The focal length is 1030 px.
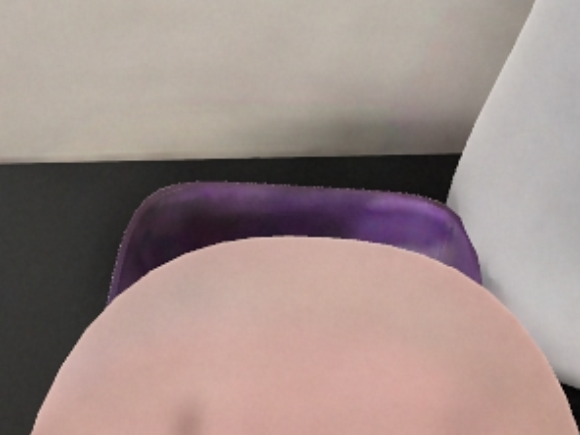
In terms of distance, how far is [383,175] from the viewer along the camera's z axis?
26.2 cm

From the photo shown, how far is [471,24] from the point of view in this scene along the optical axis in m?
0.233

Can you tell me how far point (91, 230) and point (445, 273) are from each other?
0.472ft

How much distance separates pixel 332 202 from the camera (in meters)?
0.229

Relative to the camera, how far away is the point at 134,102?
247 mm

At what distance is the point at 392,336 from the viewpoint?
0.113 meters

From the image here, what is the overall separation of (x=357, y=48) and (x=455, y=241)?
50 mm

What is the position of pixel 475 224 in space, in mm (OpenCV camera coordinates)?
(39, 1, 217)

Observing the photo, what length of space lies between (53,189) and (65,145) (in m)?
0.011

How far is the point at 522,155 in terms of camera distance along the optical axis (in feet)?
0.643

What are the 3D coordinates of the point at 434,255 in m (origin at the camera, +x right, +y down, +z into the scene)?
(0.032, 0.009, 0.232)

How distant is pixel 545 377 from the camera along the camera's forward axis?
0.115m

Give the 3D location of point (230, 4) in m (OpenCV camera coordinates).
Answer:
(-0.013, -0.046, 0.225)

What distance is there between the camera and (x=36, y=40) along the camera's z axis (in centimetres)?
23.0

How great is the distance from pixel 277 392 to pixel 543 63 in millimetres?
102

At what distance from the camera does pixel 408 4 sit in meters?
0.228
